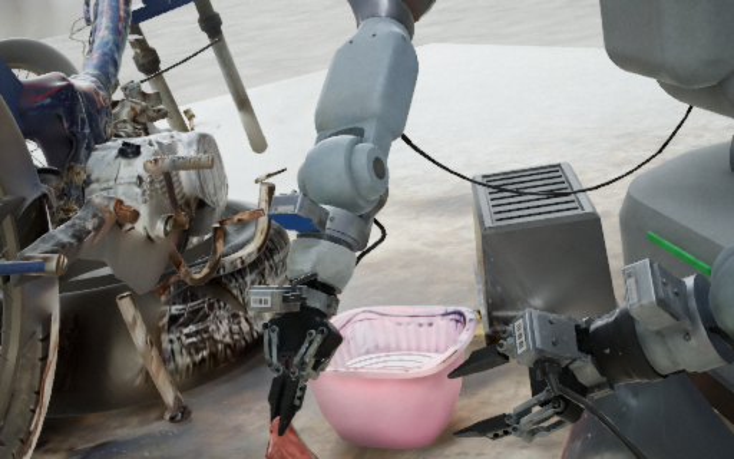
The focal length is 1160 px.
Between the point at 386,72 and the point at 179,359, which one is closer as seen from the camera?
the point at 386,72

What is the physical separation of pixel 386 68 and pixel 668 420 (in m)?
0.538

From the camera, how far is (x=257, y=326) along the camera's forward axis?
5.796 ft

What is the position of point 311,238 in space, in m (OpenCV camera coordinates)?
(-0.061, 0.010, 1.274)

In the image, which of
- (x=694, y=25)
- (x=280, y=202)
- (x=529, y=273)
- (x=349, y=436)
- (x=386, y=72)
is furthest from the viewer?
(x=529, y=273)

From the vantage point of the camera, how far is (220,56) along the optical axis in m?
2.226

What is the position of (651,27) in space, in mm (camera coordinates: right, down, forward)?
(285, -202, 1164)

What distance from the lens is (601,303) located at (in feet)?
5.404

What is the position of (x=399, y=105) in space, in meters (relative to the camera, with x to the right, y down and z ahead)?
(0.038, -0.148, 1.385)

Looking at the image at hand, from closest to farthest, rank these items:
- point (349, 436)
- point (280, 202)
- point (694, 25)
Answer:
point (694, 25) → point (280, 202) → point (349, 436)

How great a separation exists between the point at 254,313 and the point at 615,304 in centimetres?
53.6

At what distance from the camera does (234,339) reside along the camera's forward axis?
1.735 meters

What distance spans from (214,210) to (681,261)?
71.3 centimetres

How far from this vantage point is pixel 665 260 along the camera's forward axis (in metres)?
1.329

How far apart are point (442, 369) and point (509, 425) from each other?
1.346ft

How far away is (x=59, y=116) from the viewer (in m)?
1.520

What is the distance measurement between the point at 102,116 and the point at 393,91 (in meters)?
0.492

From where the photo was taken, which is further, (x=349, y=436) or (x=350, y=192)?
(x=349, y=436)

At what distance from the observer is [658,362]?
927 millimetres

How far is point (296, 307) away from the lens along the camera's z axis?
4.058 ft

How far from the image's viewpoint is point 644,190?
1421 mm

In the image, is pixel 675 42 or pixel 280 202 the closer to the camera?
pixel 675 42

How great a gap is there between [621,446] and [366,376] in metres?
0.364
